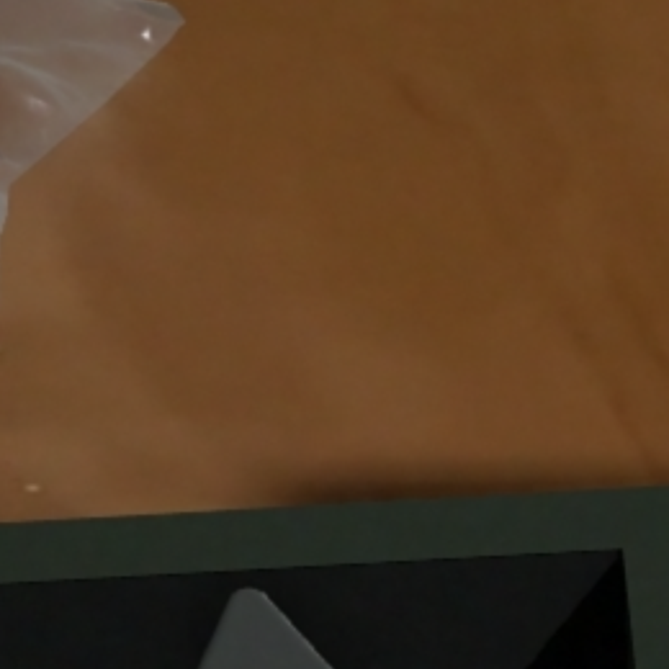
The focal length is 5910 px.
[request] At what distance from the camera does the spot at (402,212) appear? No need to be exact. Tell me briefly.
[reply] It's roughly 1.2 metres from the lens.
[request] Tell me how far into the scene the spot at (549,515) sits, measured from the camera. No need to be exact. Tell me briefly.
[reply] Roughly 0.9 metres.
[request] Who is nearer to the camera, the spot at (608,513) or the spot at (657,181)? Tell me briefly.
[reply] The spot at (608,513) is closer to the camera.
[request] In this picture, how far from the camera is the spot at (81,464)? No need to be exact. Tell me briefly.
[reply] About 1.1 metres from the camera.
